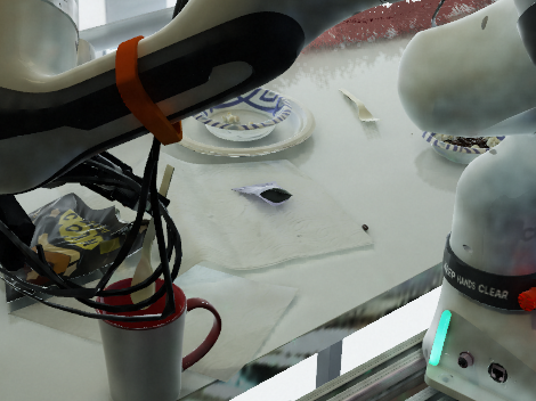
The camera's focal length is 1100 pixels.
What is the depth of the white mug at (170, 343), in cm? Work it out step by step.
Actual span ≈ 12.6 cm
Edges: (107, 374), (221, 319)
Span in the image = √((221 − 107)² + (374 − 319)²) = 127 px
Distance from the camera = focal length × actual span ÷ span in the image = 1100 × 12.6 ÷ 127 = 109.1 cm
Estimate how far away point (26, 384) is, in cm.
112.9
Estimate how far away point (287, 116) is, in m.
1.670
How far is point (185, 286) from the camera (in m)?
1.289
